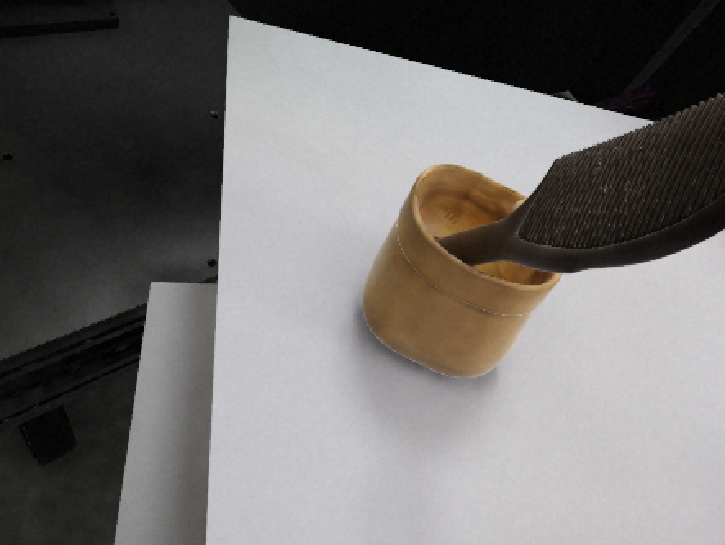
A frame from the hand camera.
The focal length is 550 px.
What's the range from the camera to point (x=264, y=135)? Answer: around 33.7 centimeters
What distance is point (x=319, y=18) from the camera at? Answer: around 131.9 centimeters
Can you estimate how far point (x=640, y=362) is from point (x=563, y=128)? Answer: around 22.5 centimeters
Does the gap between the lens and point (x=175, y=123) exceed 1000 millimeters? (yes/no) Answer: no
